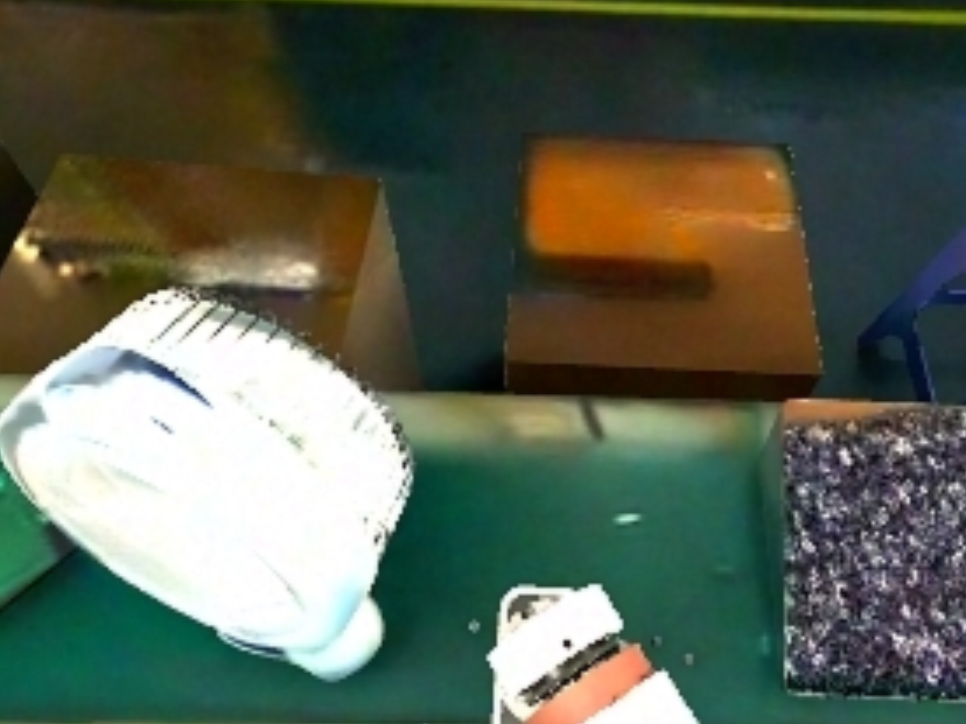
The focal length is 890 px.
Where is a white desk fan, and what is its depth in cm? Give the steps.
Location: (208, 466)
Edges: (69, 357), (377, 562)
Apparent size = sqrt((377 - 69)^2 + (562 - 357)^2) = 370 px
Physical size ≈ 21.0 cm
Depth = focal length * physical size / apparent size = 890 * 21.0 / 370 = 50.5 cm
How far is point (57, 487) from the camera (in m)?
0.615
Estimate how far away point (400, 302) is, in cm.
131.2
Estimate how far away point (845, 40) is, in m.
2.161
